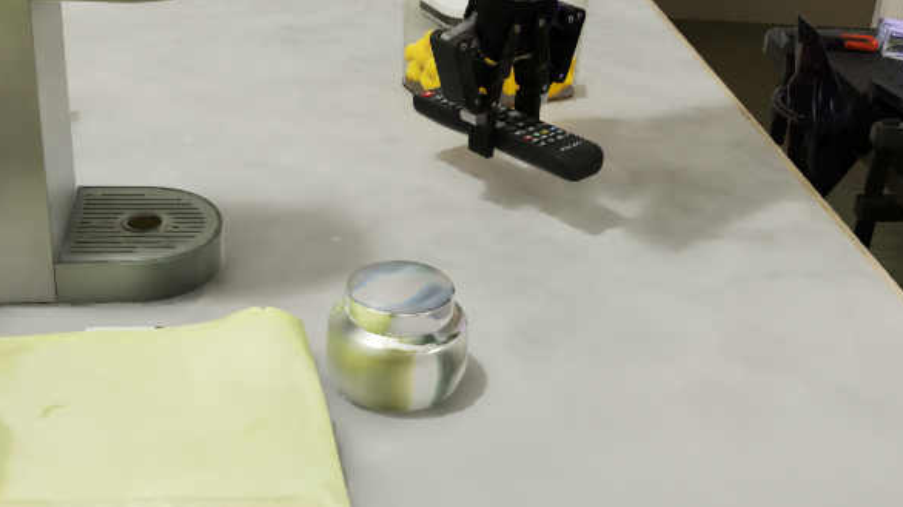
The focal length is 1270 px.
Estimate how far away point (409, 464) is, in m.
0.679
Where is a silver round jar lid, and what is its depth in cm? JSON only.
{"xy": [382, 285], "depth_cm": 72.2}
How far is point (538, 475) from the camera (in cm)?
68.2
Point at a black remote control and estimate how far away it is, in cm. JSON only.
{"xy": [569, 165], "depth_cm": 90.1}
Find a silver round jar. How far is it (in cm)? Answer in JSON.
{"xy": [361, 353], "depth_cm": 70.2}
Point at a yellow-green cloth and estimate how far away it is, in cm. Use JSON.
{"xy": [244, 478], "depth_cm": 61.6}
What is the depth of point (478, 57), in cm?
93.0
